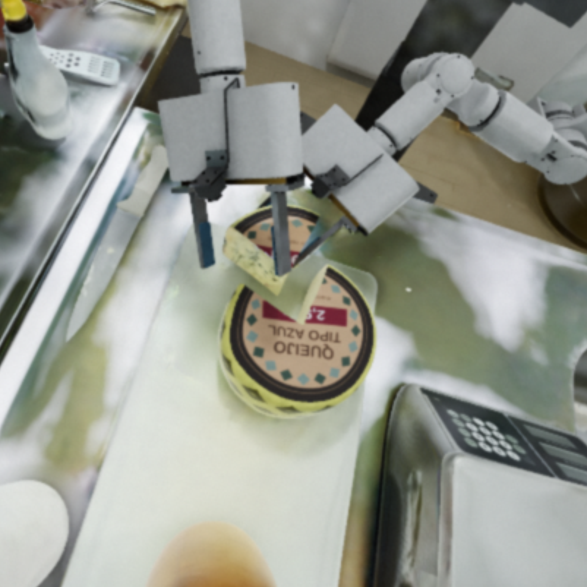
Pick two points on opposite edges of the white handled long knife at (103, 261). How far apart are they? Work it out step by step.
Physical size ≈ 32.2 cm
Opposite edges: (66, 335), (162, 146)
Size in pixels = √((162 − 66)² + (335 − 146)²) = 212 px
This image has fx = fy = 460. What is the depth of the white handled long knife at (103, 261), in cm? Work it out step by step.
Depth = focal length × physical size / size in pixels = 460 × 32.2 / 212 = 69.9 cm
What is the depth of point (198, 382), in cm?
61.0
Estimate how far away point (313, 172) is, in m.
0.61
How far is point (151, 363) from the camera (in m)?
0.61
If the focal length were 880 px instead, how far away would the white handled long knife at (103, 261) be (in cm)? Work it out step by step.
Depth = focal length × physical size / size in pixels = 880 × 32.2 / 212 = 133.7 cm
